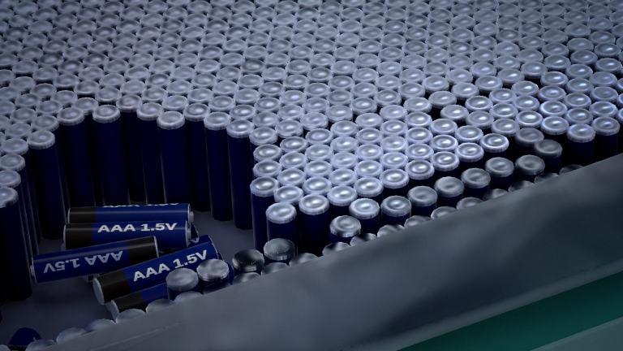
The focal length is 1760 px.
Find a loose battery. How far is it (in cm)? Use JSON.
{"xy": [143, 252], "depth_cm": 61.1}
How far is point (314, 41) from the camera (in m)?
0.676
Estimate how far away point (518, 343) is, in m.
0.598
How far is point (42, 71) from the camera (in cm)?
66.5
